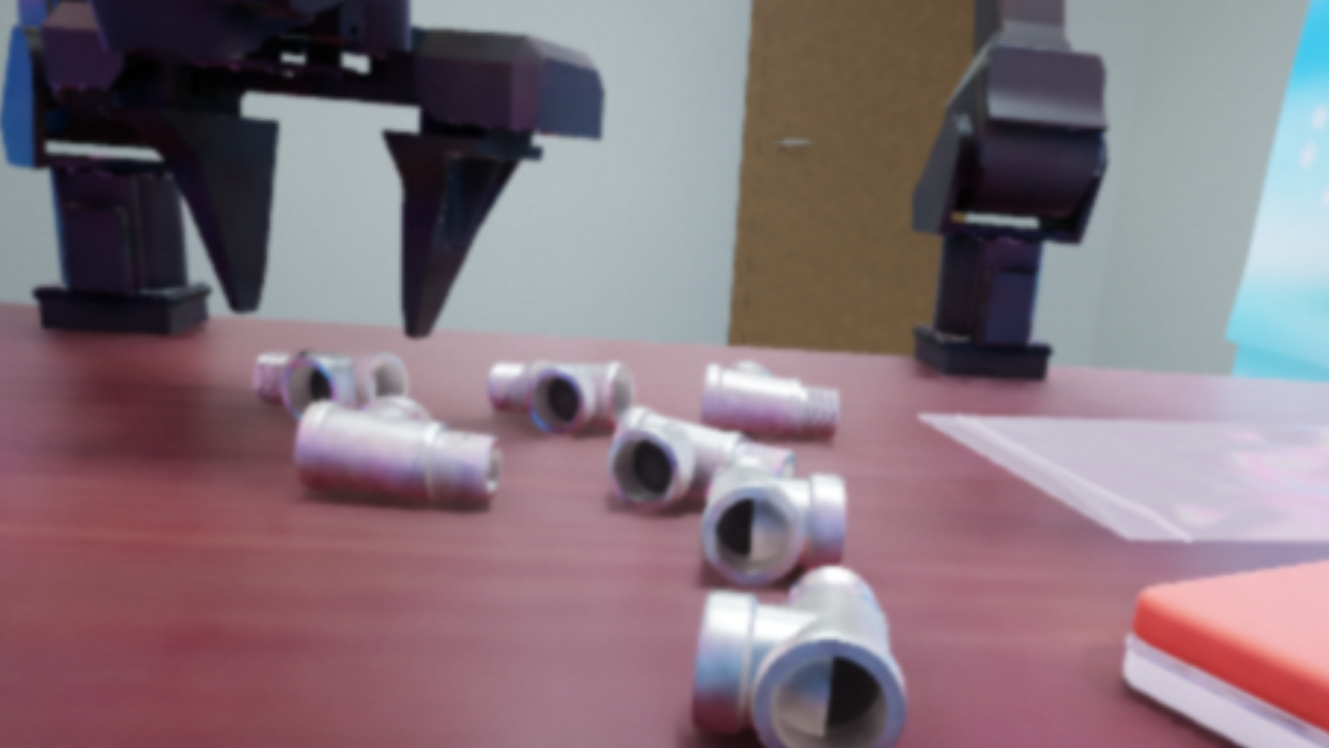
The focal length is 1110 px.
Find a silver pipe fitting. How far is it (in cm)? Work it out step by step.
Position in the image: (582, 403)
Opposite edges: (490, 397), (632, 397)
Size in pixels = 632 - 490 = 142 px
Physical size ≈ 5.5 cm
Depth = focal length × physical size / size in pixels = 1110 × 5.5 / 142 = 43.0 cm
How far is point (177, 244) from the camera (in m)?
0.56
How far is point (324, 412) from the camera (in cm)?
31.2
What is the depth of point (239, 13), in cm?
30.8
